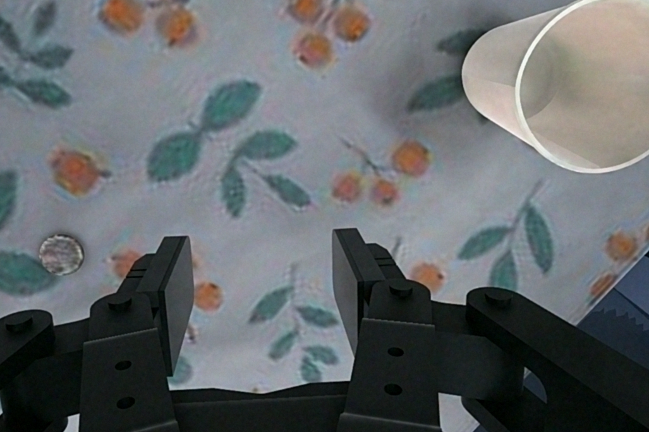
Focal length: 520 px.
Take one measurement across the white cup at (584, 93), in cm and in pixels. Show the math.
Actual size ≈ 7.4 cm
Edge pixels: (555, 8), (611, 171)
Size in the image = sqrt((611 - 555)^2 + (171 - 8)^2) = 172 px
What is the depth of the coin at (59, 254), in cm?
28.9
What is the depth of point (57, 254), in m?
0.30
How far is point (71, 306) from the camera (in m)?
0.31
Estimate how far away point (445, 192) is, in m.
0.31
